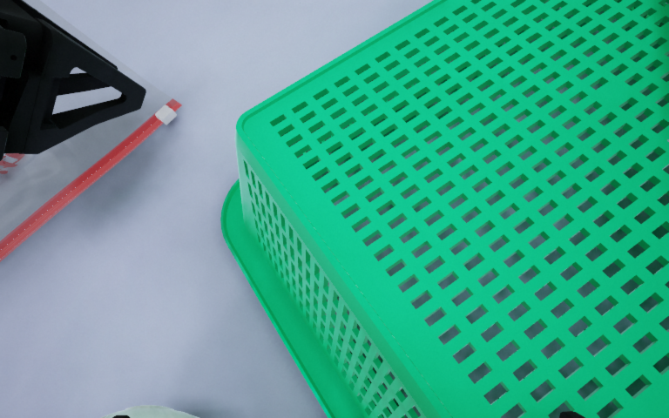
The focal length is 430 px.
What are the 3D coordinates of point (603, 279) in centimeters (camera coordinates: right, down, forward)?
(9.0, 2.4, 14.5)

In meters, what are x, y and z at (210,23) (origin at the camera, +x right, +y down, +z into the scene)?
(-0.109, -0.162, 0.379)

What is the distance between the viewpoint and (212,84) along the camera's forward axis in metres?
0.346

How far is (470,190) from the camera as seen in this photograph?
6.55 inches

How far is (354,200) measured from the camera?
0.171m

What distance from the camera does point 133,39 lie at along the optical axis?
15.05 inches

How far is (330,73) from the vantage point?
0.204 meters

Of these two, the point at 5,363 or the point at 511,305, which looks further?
the point at 5,363

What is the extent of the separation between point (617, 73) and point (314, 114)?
0.778ft

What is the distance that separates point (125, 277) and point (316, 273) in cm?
16.0

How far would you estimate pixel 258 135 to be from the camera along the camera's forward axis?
0.193 meters

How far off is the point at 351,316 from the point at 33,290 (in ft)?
0.774

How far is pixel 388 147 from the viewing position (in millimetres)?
180

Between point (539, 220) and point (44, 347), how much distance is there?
284mm

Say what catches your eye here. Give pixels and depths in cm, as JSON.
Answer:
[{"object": "green plastic basket", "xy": [319, 118], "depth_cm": 19.2}]

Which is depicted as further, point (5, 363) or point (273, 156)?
point (5, 363)

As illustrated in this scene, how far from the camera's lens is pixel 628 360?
0.133m

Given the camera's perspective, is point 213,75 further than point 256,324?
Yes
